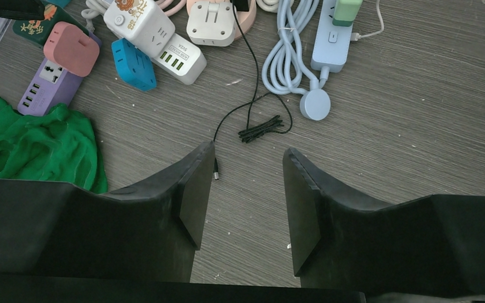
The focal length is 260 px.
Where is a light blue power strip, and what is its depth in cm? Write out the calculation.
Pixel: (336, 49)
Opposite edges: (315, 37), (349, 44)
Apparent size = √((349 - 315)² + (44 - 37)²) = 35 px
Real size ≈ 4.3 cm
Distance = focal length · real size / apparent size = 260 · 4.3 / 35 = 31.9 cm
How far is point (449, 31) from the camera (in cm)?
34.8
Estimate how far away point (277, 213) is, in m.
0.342
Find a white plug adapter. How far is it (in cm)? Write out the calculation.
Pixel: (206, 31)
Opposite edges: (210, 45), (213, 2)
Apparent size = √((213 - 210)² + (45 - 2)²) = 43 px
Real size ≈ 5.7 cm
Distance = focal length · real size / apparent size = 260 · 5.7 / 43 = 34.5 cm
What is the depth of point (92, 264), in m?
0.040
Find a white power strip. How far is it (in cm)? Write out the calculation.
Pixel: (178, 58)
Opposite edges: (169, 73), (190, 42)
Apparent size = √((190 - 169)² + (73 - 42)²) = 37 px
Real size ≈ 5.5 cm
Distance = focal length · real size / apparent size = 260 · 5.5 / 37 = 38.6 cm
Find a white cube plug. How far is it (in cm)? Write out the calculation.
Pixel: (139, 24)
Opposite edges: (126, 39), (155, 2)
Apparent size = √((155 - 126)² + (39 - 2)²) = 47 px
Real size ≈ 5.6 cm
Distance = focal length · real size / apparent size = 260 · 5.6 / 47 = 31.0 cm
